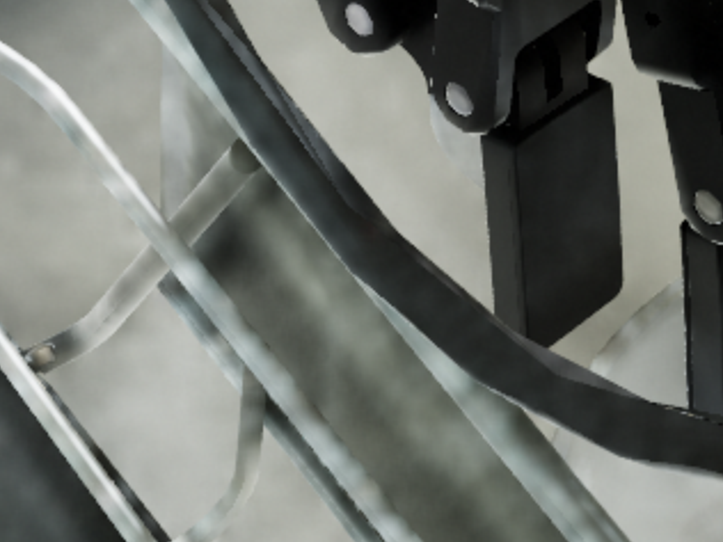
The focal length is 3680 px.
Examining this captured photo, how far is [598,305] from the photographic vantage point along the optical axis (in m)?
0.539

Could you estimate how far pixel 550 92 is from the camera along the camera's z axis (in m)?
0.516

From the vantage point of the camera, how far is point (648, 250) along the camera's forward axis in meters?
0.582

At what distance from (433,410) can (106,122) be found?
0.548ft

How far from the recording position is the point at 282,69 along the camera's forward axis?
1.972 ft

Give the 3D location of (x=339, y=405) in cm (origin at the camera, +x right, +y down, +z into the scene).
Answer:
(-0.3, 1.7, 46.6)

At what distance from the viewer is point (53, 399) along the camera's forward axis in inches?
20.34

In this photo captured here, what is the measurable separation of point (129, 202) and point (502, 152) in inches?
2.46

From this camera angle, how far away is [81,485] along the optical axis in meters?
0.508

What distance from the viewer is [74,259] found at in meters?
0.575

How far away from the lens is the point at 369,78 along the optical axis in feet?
1.971

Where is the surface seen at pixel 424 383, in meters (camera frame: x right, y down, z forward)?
(0.007, 0.013, 0.437)

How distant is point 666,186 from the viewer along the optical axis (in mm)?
590

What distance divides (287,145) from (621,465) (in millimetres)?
197

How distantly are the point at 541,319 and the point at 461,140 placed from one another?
2.9 centimetres

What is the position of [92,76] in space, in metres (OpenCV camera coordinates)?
(-0.043, -0.031, 0.598)
